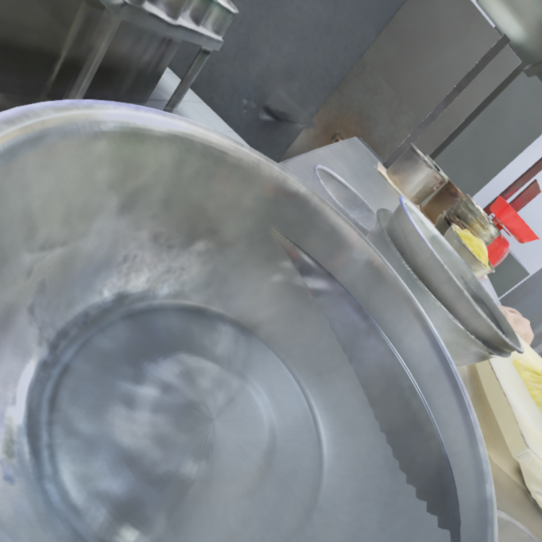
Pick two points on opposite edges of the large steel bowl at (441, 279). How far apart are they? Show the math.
Real size ≈ 19.2 cm
Edge pixels: (393, 212), (510, 352)
Size in the image = √((510 − 393)² + (352 − 212)²) = 182 px
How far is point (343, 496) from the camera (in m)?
0.22
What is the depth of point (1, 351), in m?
0.14
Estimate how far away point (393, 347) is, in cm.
25.7
